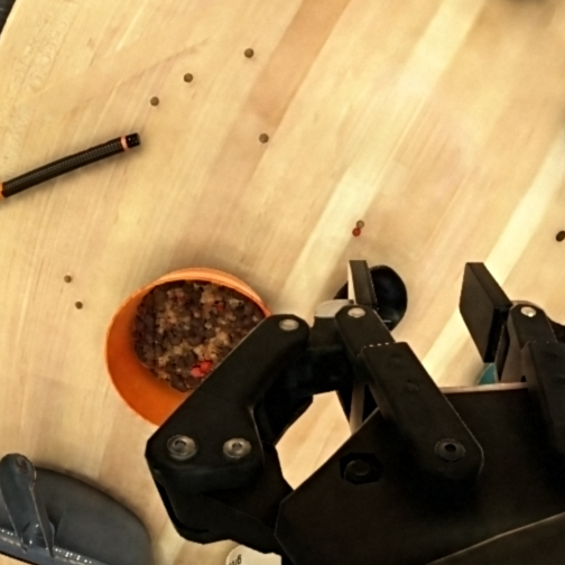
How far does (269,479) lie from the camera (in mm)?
77

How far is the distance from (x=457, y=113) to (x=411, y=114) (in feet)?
0.11

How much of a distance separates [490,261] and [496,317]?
21.3 cm

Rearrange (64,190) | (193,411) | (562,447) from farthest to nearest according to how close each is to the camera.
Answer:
(64,190) > (193,411) > (562,447)

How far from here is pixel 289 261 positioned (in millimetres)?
303

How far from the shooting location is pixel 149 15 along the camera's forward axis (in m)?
0.23

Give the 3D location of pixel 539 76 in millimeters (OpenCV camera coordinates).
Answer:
(184, -152, 261)

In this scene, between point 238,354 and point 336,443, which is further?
point 336,443

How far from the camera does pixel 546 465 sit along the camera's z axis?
6.6 cm

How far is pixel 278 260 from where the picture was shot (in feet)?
0.99

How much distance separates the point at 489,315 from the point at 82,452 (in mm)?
365

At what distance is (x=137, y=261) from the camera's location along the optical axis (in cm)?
29.5

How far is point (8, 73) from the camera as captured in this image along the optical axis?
0.781ft

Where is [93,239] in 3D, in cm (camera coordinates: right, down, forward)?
(-13.0, -2.9, 28.6)

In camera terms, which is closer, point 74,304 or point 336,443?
point 74,304

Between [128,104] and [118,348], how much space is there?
0.16 meters

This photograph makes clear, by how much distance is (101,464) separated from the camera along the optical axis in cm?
36.2
